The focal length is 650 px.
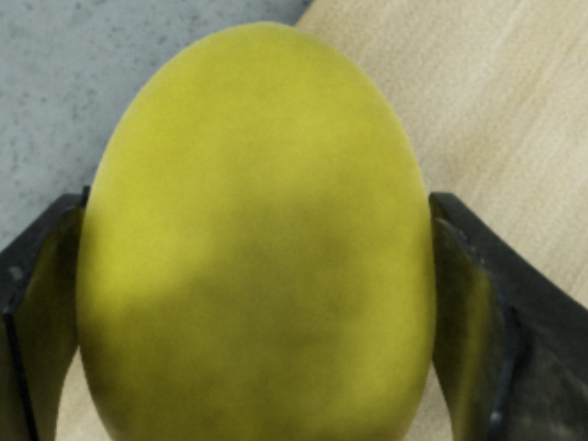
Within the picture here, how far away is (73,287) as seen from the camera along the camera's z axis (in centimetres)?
10.8

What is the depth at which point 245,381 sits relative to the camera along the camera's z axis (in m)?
0.087

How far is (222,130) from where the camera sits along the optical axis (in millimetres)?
93

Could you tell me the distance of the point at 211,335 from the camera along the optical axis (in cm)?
8.7

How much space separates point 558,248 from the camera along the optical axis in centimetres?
17.7

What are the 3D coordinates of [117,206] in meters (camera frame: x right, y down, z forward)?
(-0.026, -0.002, 0.096)

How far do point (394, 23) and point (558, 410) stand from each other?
13.6cm

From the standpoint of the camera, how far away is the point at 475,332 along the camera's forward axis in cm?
9.0

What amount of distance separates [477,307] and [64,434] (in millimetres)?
120

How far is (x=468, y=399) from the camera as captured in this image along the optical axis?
0.094 meters

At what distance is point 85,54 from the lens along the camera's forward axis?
198 millimetres

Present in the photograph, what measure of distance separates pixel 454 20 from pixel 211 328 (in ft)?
0.439

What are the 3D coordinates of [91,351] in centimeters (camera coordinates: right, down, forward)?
(-3.1, 1.9, 9.8)
